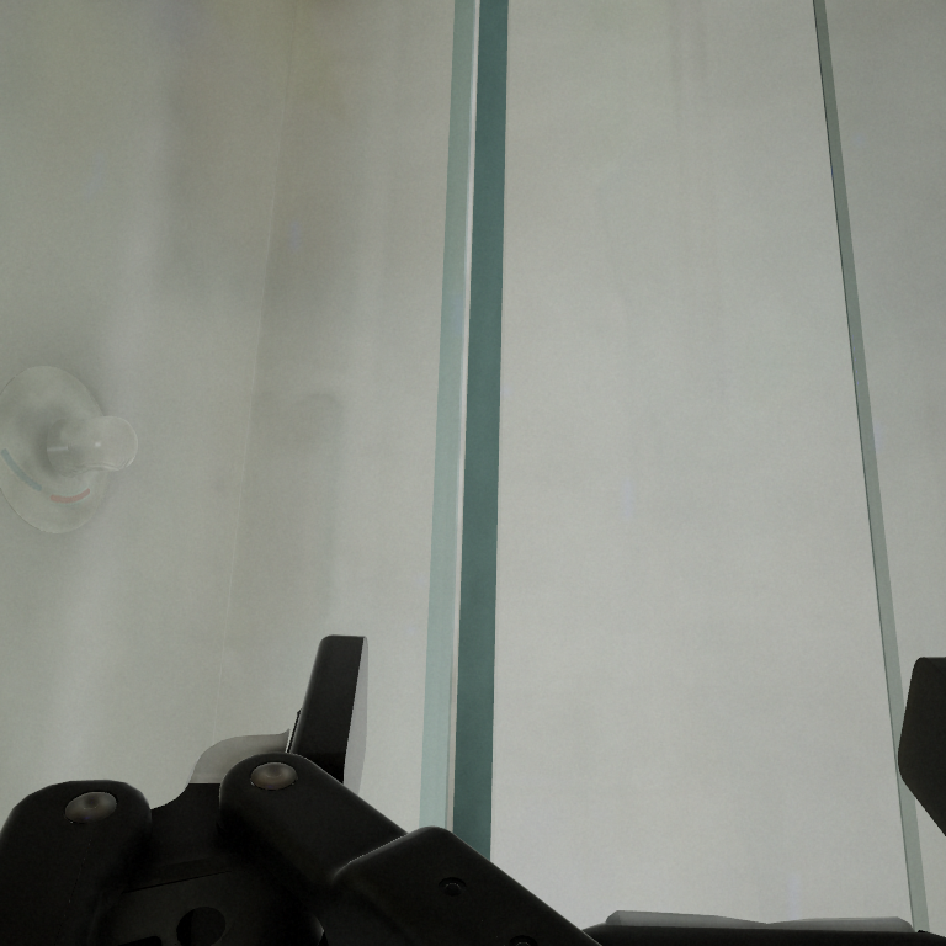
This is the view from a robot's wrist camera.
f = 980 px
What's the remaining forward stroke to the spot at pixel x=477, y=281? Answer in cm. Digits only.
1.9

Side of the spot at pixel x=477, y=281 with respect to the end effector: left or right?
left

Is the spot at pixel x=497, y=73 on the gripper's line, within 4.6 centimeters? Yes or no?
no

